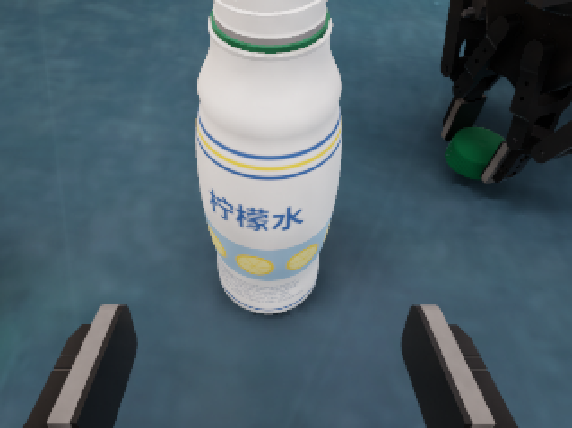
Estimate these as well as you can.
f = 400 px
(1) quick q: the green cap at (x=470, y=142) farther from cam than pixel (x=151, y=94)? (Y/N)
Solution: N
(2) quick q: the white bottle at (x=262, y=29) farther from cam than pixel (x=474, y=299)? (Y/N)
Solution: N
(3) quick q: pixel (x=542, y=291) farther from cam than pixel (x=291, y=122)? (Y/N)
Solution: Y
(4) quick q: pixel (x=300, y=174) farther from cam than pixel (x=488, y=158)? (Y/N)
Solution: N
